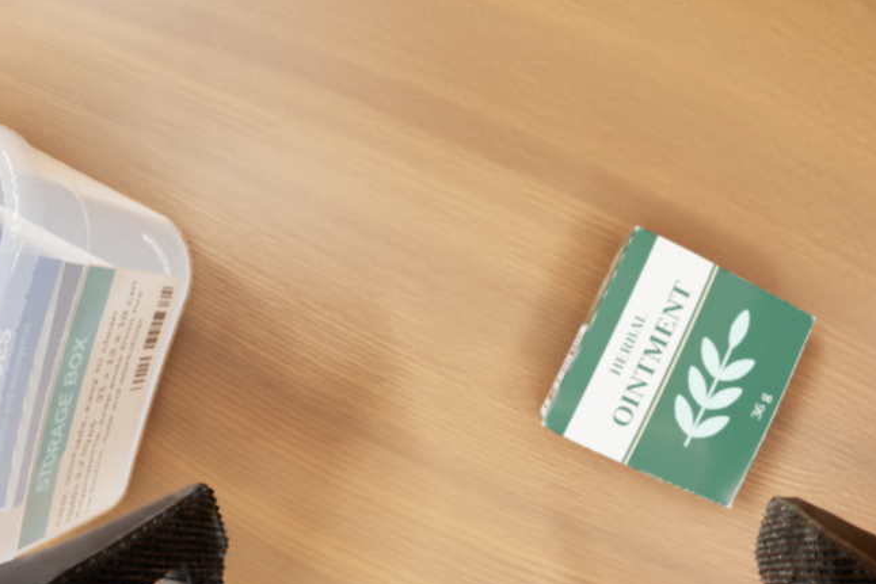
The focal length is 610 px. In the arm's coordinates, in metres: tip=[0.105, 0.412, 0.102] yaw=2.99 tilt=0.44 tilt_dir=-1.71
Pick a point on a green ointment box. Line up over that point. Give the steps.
Green ointment box: pixel (678, 399)
Going straight down, the gripper lands at: (504, 439)
Offset right in the picture ≈ 0.050 m
Offset up in the picture ≈ 0.015 m
Picture right, in the arm's axes = (cos(yaw), sin(yaw)) = (cos(2.99), sin(2.99)) = (-0.989, 0.151)
Picture up, in the arm's axes = (-sin(yaw), cos(yaw)) = (-0.151, -0.989)
Move = offset right * picture right + offset up * picture up = 0.050 * (-0.989, 0.151) + 0.015 * (-0.151, -0.989) = (-0.052, -0.007) m
Goal = tip + move = (0.105, 0.412) + (-0.052, -0.007) = (0.053, 0.405) m
Length of the move = sqrt((-0.052)^2 + (-0.007)^2) = 0.052 m
Lined up already (within 0.02 m)? 0.052 >= 0.02, so no
